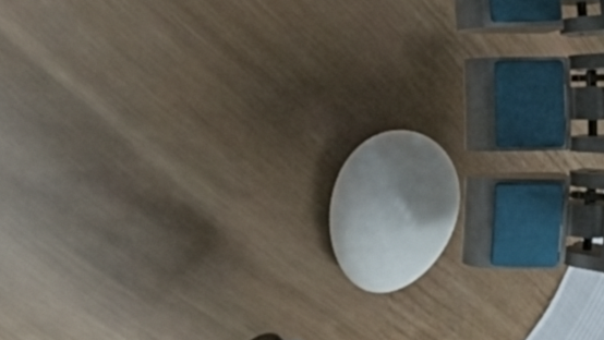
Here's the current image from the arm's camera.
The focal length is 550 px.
### Determine the physical width of the white ball at column 381, row 203. Round it. Use a full sentence.
Side to side, the width of the white ball at column 381, row 203 is about 4 cm.

### Report the depth value at the white ball at column 381, row 203. Round it. Use a full sentence.
Looking through the camera, the white ball at column 381, row 203 is about 17 cm away.

